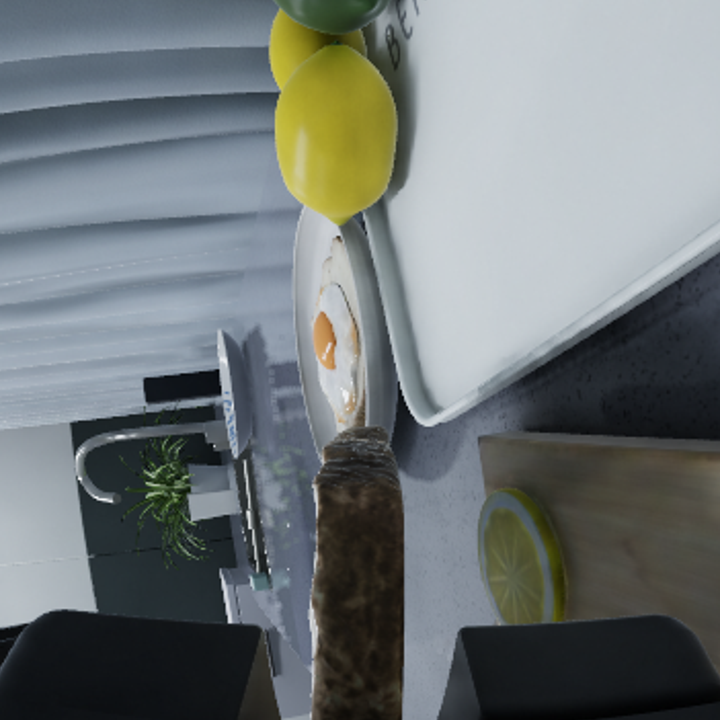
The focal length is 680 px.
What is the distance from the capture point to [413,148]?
12.52 inches

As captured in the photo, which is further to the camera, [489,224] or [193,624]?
[489,224]

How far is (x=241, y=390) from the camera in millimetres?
1171

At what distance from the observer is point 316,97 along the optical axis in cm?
29.9

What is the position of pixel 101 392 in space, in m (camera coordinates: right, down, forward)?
(-0.768, 0.096, 1.924)

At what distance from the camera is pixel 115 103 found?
63.0 cm

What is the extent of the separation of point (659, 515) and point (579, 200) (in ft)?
0.32

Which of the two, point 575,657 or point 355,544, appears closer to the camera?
point 575,657

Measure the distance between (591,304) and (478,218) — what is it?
8.0 centimetres

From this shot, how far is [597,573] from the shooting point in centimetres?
18.0

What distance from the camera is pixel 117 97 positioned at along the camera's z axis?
582 mm

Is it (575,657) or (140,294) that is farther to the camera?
(140,294)

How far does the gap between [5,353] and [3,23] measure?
1003 mm

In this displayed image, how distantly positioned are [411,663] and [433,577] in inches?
3.99

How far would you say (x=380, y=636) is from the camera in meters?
0.12

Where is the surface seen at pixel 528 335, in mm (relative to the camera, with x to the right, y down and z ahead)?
(59, -9, 236)

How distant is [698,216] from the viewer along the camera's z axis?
147 millimetres
